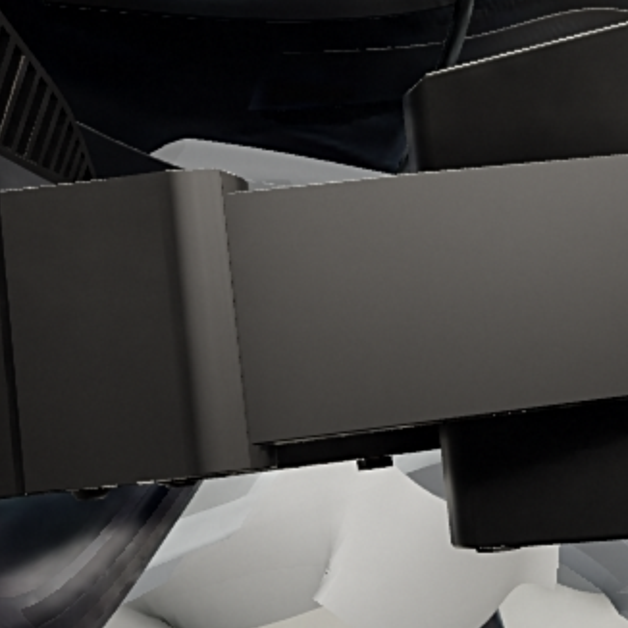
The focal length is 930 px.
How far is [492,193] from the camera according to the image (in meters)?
0.086

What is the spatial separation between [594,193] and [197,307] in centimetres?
3.8

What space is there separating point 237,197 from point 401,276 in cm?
1.6

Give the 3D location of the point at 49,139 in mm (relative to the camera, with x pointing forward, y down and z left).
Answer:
(154, -26, 40)

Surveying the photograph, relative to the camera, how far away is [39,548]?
16.5 centimetres

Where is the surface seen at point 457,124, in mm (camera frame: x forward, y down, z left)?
(103, -21, -16)

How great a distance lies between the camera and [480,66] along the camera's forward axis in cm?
10.3

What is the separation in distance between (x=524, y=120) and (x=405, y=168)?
0.914 feet

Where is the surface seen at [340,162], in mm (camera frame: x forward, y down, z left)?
(379, -59, -11)

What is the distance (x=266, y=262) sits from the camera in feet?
0.281

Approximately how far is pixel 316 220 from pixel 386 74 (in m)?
0.301

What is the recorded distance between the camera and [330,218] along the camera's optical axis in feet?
0.282

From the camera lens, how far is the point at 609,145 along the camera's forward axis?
0.312 feet

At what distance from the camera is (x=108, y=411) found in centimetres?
8.4

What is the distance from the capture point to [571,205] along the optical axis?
0.086 meters

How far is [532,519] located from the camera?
0.310 feet
